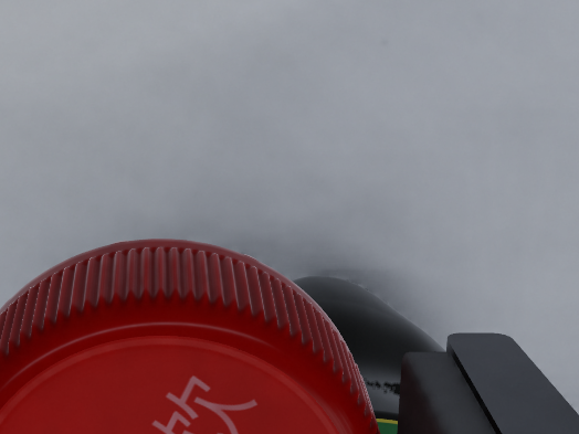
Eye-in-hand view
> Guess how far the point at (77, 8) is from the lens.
202 millimeters
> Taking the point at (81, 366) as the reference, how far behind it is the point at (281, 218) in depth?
143 millimeters
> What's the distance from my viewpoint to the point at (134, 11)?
203 millimeters
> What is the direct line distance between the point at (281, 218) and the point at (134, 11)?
44 millimeters
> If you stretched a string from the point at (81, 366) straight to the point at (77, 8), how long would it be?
138 millimeters
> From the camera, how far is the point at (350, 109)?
212 millimeters
